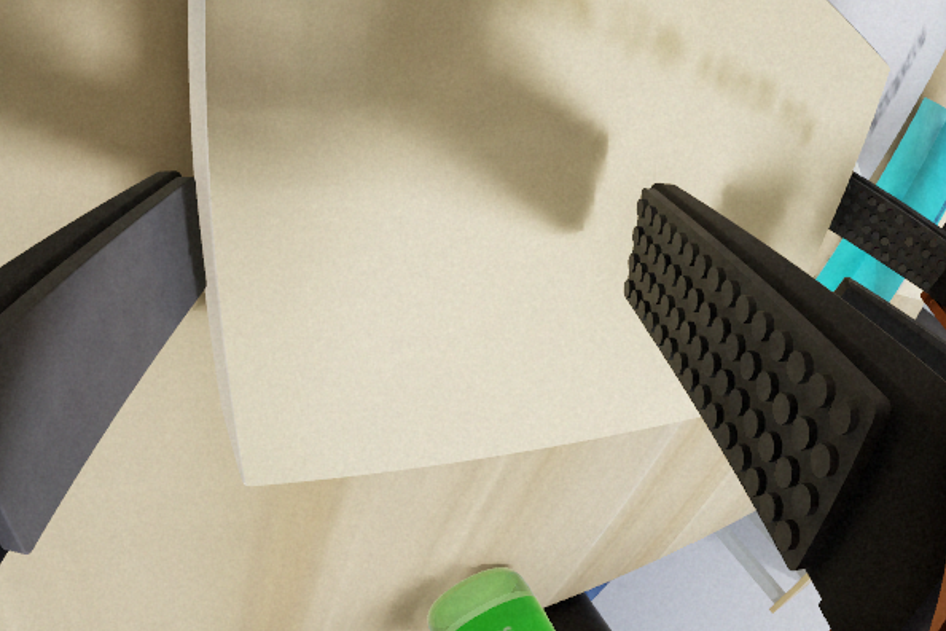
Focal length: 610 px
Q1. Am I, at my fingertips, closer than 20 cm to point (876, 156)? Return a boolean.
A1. false

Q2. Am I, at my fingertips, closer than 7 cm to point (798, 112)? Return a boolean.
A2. false

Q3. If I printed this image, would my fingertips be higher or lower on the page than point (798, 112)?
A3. lower

